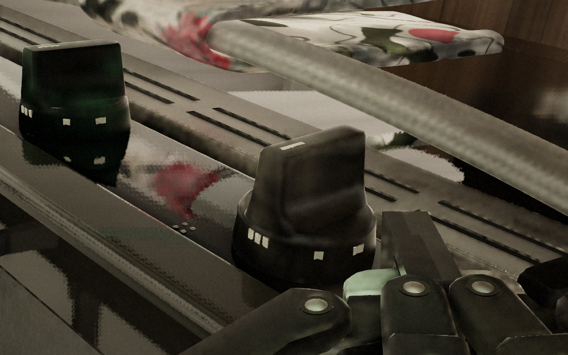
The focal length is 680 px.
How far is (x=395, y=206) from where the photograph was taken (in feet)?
0.965

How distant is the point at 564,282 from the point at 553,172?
0.304 ft

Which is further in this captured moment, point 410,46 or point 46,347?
point 410,46

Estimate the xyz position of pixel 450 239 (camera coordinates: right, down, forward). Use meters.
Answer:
(0.066, 0.025, 0.270)

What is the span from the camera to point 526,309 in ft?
0.382

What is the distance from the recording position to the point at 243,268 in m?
0.230

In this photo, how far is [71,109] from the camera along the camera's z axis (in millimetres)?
315

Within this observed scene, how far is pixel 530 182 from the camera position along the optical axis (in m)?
0.247

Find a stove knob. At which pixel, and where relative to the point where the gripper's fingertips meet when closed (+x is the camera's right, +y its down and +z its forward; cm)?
[82, 103], offset (-12.5, -5.3, 15.3)

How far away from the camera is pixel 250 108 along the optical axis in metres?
0.407

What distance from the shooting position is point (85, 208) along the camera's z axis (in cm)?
23.0

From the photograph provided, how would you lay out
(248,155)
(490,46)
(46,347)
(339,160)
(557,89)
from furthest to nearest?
(557,89) > (490,46) > (248,155) > (339,160) > (46,347)

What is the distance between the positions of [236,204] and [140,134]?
0.088 metres

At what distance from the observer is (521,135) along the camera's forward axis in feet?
0.903

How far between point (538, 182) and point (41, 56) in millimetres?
219

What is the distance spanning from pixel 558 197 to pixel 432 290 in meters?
0.138

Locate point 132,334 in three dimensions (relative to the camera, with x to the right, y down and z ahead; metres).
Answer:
(-0.045, 0.047, 0.203)

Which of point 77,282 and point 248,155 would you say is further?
point 248,155
